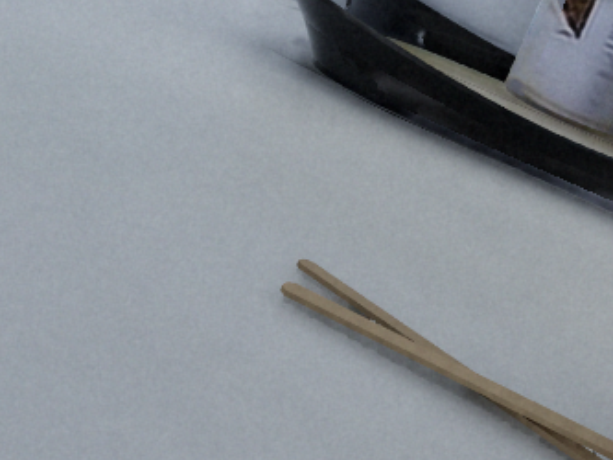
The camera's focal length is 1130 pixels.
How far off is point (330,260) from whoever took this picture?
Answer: Approx. 274 mm.
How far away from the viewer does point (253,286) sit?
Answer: Approx. 239 mm.
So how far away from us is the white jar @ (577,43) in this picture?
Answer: Approx. 645 mm.
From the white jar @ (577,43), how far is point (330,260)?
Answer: Approx. 417 mm.
